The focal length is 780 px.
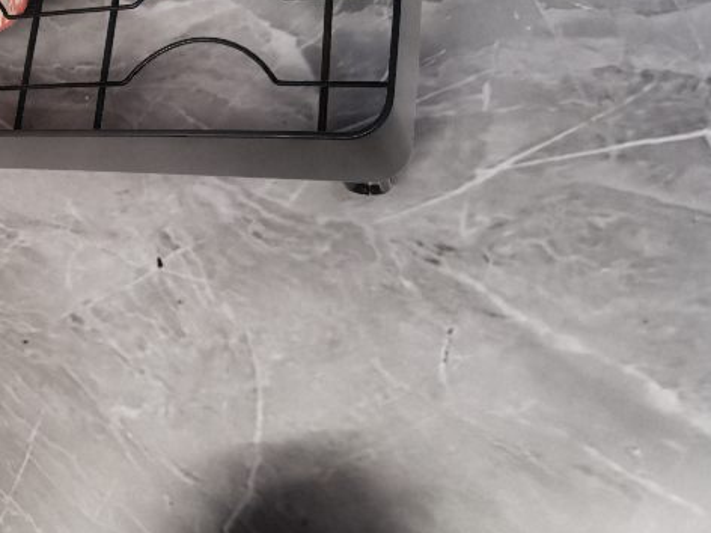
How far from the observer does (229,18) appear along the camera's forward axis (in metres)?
0.31

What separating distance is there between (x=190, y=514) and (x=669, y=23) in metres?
0.27

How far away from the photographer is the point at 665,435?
26.5 cm

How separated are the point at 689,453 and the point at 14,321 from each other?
0.903 ft

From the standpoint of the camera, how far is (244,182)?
30.3 cm

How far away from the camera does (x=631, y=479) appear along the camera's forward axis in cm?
26.5

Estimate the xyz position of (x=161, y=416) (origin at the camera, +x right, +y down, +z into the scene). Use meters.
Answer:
(-0.075, 0.059, 0.296)

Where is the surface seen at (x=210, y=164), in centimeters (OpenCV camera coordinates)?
(-4.9, -3.5, 26.0)

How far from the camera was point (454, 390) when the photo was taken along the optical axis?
280mm

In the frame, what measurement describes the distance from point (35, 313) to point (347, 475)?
147 mm

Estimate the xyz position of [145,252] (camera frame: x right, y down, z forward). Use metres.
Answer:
(-0.084, -0.006, 0.306)

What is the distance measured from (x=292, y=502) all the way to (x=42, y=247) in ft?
0.49

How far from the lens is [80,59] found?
32.3 cm

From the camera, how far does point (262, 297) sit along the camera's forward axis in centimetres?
29.6

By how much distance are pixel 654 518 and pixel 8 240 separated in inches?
11.24

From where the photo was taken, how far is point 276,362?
29.2 centimetres

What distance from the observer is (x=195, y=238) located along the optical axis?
0.30m
